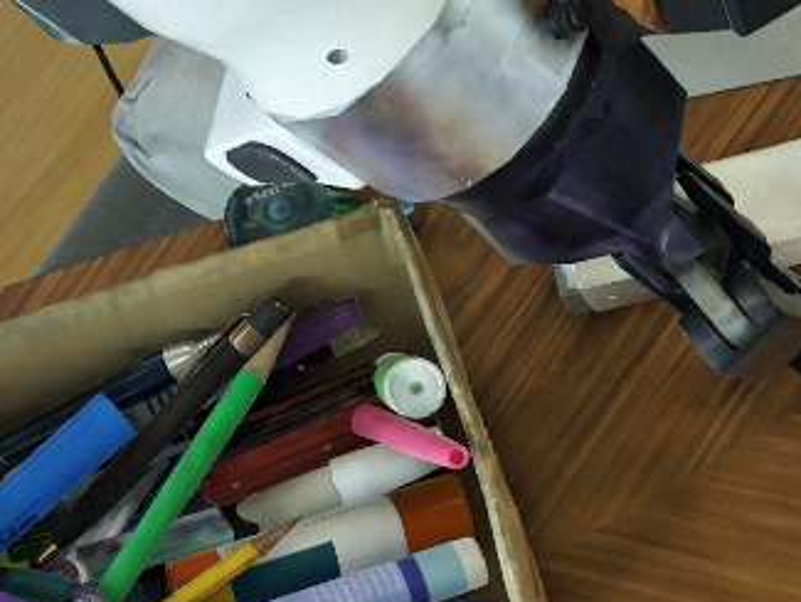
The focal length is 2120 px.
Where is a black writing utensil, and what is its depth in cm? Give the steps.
Position in the image: (262, 321)
Edge pixels: (37, 559), (278, 298)
Apparent size = sqrt((278 - 37)^2 + (559 - 298)^2) = 355 px
Actual size: about 12.4 cm
Distance = focal length * actual size / apparent size = 2120 * 12.4 / 355 = 74.1 cm
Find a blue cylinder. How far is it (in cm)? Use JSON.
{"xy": [43, 484], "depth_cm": 70.3}
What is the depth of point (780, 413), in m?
0.754
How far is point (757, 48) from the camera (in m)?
1.184
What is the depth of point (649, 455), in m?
0.757
